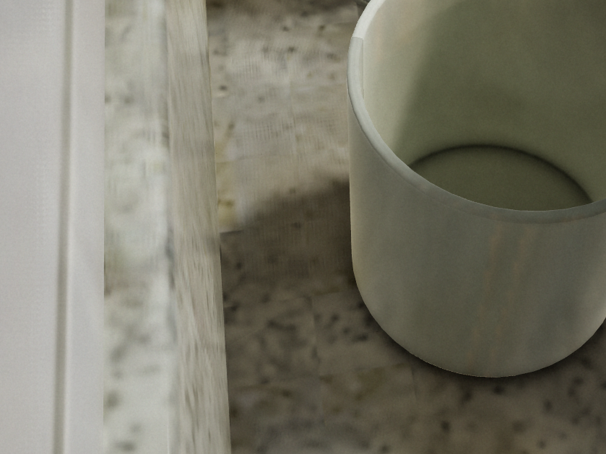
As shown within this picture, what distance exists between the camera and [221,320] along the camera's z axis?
0.303m

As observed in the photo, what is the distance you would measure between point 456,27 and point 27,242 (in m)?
0.153

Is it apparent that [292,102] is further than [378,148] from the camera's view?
Yes

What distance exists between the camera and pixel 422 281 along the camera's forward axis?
255 millimetres

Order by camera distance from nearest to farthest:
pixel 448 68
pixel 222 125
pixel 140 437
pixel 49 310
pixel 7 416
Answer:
pixel 7 416 → pixel 49 310 → pixel 140 437 → pixel 448 68 → pixel 222 125

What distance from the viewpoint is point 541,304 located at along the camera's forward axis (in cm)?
25.1

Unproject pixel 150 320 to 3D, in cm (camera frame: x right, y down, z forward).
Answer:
(-3.0, 1.8, 20.7)

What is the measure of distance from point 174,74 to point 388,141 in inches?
3.04

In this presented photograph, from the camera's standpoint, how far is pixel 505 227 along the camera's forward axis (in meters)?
0.218

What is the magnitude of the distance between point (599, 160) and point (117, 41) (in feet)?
0.468

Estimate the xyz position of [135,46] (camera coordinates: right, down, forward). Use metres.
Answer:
(-0.038, -0.041, 0.239)

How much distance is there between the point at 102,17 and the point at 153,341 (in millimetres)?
81

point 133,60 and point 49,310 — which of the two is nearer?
point 49,310

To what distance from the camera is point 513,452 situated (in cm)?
28.6

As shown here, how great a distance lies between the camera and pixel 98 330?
0.661 ft

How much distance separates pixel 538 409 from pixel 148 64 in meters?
0.144

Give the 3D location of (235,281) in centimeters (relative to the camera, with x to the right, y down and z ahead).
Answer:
(-2.0, 1.6, 31.6)

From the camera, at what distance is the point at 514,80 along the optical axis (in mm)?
297

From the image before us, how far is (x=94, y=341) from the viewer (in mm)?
197

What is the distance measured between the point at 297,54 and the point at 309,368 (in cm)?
11.2

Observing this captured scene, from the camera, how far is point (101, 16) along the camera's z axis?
239 mm

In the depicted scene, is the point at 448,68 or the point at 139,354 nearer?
the point at 139,354

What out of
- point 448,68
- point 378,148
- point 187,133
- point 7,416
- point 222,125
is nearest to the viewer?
point 7,416
